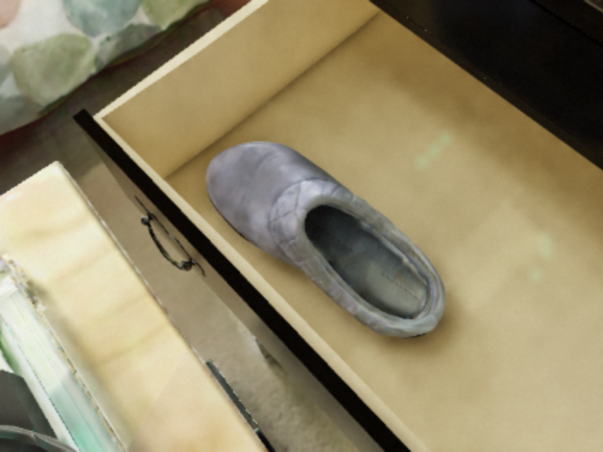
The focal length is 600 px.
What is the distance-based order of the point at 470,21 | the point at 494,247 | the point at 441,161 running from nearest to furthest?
1. the point at 470,21
2. the point at 494,247
3. the point at 441,161

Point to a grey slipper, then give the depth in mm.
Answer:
[274, 178], 537 mm

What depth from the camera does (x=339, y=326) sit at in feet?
1.82

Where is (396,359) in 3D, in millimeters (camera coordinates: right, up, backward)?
(85, -120, -540)

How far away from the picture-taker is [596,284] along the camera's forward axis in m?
0.56

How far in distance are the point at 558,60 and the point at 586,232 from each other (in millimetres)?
230

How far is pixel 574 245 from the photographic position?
0.58 metres

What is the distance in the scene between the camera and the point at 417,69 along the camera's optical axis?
67.0 centimetres

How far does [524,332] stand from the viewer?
54.4 cm

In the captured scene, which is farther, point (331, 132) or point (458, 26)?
point (331, 132)

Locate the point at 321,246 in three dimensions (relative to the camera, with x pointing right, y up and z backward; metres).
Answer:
(0.018, -0.019, -0.556)

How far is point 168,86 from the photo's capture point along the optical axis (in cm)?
53.1

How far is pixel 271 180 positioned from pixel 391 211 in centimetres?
13.6

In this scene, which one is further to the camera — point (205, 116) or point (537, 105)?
point (205, 116)

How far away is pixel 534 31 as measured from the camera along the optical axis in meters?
0.41

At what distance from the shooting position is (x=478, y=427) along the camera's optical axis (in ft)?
1.68

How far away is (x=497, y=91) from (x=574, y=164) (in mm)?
183

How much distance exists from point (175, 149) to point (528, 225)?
359 mm
